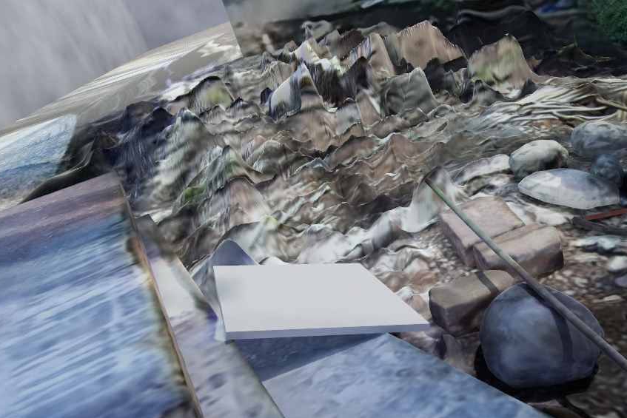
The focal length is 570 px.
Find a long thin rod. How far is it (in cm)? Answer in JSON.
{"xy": [555, 302], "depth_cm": 57.7}
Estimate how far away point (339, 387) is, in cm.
58.7
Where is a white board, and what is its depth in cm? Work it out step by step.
Position in the image: (334, 312)
Opposite edges: (219, 302), (401, 299)
Size in pixels = √((401 - 219)² + (302 - 299)²) = 182 px
Actual size ≈ 23.7 cm
Distance from the camera = focal length × actual size / size in pixels = 570 × 23.7 / 182 = 74.2 cm
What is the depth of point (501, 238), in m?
0.782
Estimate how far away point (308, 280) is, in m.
0.815
